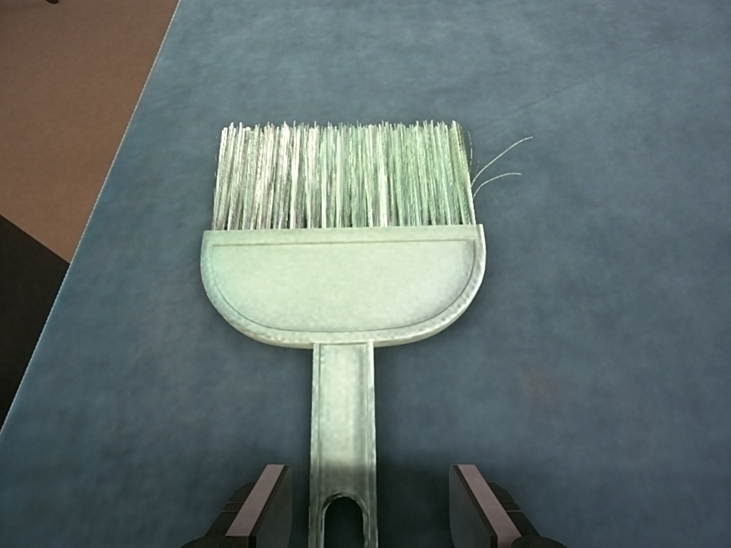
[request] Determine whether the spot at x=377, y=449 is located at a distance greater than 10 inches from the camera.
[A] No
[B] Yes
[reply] A
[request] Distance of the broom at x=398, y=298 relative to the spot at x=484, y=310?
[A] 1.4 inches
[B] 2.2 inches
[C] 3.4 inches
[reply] A
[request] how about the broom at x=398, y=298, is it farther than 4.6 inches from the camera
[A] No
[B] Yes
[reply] B
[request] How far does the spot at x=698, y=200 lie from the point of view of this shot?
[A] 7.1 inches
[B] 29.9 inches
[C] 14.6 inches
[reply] A
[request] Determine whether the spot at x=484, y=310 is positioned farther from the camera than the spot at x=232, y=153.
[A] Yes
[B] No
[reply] B
